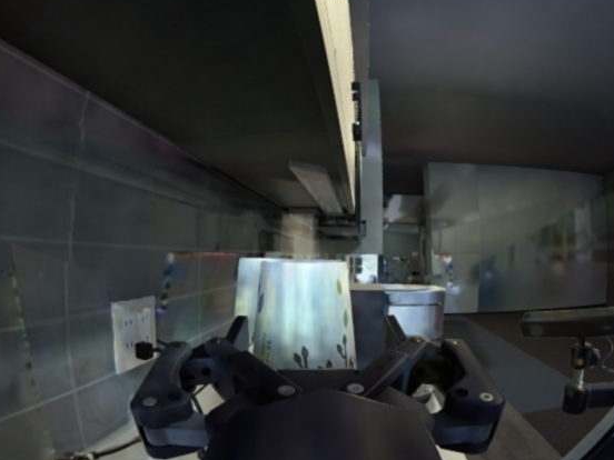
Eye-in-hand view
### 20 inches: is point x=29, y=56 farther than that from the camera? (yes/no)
No.

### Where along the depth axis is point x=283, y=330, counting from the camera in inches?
8 inches.

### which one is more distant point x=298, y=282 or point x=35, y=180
Point x=35, y=180.

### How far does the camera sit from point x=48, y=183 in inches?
12 inches.

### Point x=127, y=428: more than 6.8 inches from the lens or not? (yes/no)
Yes.

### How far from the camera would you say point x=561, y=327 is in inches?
12 inches.

